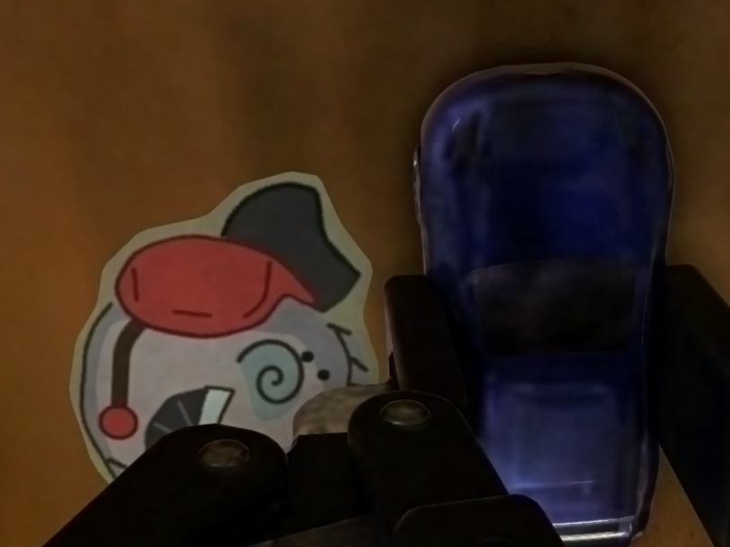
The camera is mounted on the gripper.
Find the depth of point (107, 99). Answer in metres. It's 0.172 metres away.
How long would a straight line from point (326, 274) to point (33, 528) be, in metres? Roughly 0.065 metres in a straight line.
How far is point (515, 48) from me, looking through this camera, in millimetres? It's roughly 172 millimetres from the lens.
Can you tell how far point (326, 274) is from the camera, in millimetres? Close to 184 millimetres.
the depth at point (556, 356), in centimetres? 15.6 centimetres.
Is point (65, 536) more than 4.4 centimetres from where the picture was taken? Yes
